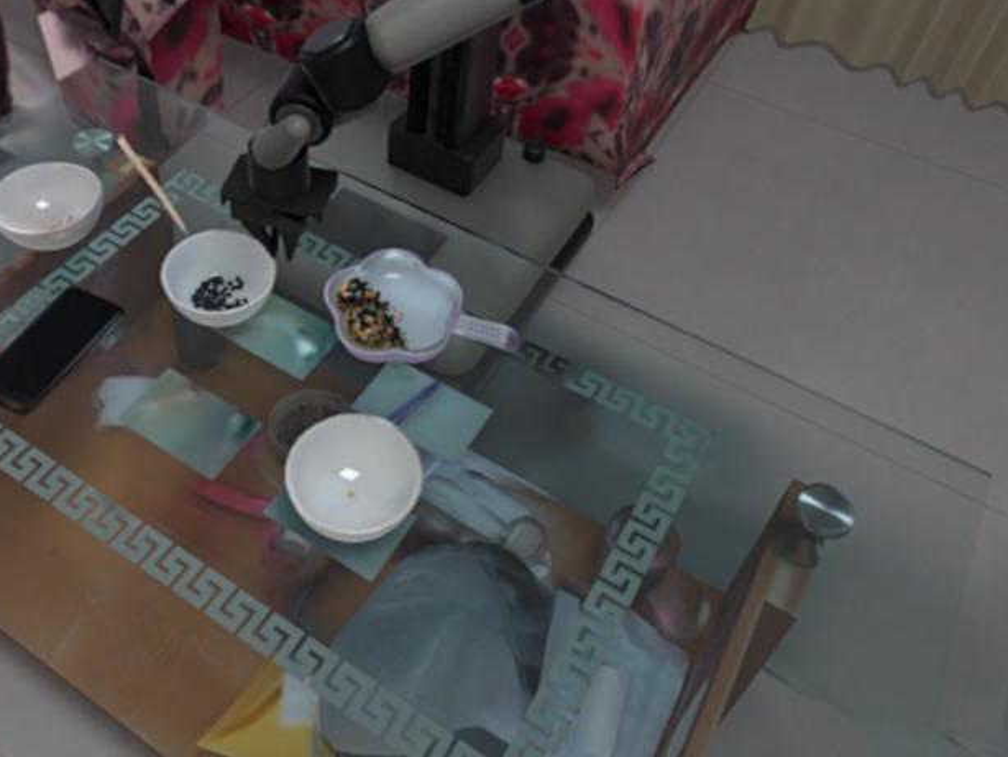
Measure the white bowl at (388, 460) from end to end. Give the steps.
True span: about 12.3 cm
Edges: (307, 523), (402, 428)
Span in the image = sqrt((402 - 307)^2 + (523 - 428)^2) = 134 px
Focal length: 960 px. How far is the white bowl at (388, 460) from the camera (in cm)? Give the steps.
Distance from the camera = focal length * true span / span in the image = 960 * 12.3 / 134 = 88.1 cm
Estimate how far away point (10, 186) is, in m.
1.098
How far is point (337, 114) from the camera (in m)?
0.825
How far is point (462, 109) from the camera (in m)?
1.453
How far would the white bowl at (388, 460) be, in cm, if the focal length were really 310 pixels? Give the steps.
Distance from the camera = focal length * true span / span in the image = 310 * 12.3 / 134 = 28.5 cm
